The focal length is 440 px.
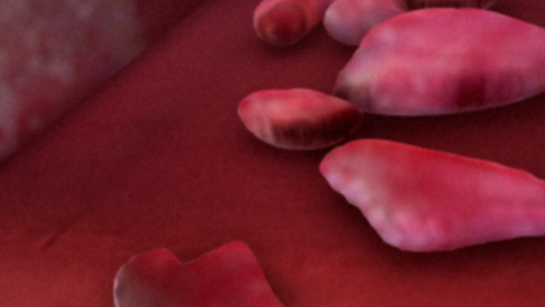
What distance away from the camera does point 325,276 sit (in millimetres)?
68

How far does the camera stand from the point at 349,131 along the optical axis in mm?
90

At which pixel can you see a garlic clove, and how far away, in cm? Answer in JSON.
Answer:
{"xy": [378, 171], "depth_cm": 6.7}

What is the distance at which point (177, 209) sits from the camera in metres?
0.088

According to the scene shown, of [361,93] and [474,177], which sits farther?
[361,93]

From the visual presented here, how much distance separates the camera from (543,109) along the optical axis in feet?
0.297

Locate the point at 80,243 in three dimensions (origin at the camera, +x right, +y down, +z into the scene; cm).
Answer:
(-3.8, 1.8, 8.5)

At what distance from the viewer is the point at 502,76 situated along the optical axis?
0.275 ft

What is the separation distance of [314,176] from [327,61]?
0.055 metres

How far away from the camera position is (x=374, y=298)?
0.206ft

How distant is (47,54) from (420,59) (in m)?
0.108

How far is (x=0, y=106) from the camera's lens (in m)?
0.118

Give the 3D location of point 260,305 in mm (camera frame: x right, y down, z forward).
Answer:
(-2, 19, 57)

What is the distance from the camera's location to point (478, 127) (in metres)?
0.090

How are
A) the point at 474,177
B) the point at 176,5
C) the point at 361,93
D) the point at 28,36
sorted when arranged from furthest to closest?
the point at 176,5 > the point at 28,36 > the point at 361,93 > the point at 474,177

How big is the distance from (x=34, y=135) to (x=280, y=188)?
0.275 feet

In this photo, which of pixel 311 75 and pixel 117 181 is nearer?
pixel 117 181
